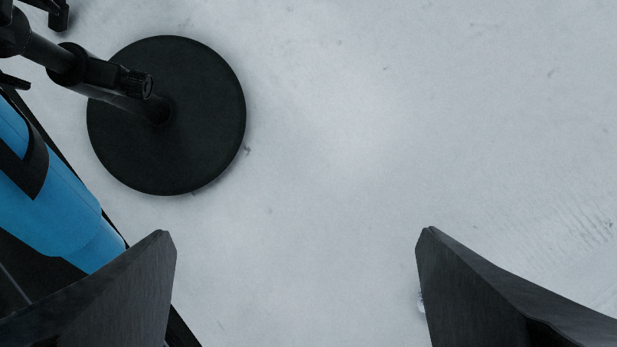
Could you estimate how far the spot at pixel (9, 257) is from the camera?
40.1 centimetres

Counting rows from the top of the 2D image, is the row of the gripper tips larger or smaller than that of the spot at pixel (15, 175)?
larger

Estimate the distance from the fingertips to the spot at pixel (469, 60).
29.1 centimetres

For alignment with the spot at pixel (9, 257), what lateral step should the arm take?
21.8 centimetres left

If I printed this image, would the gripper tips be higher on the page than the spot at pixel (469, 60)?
no

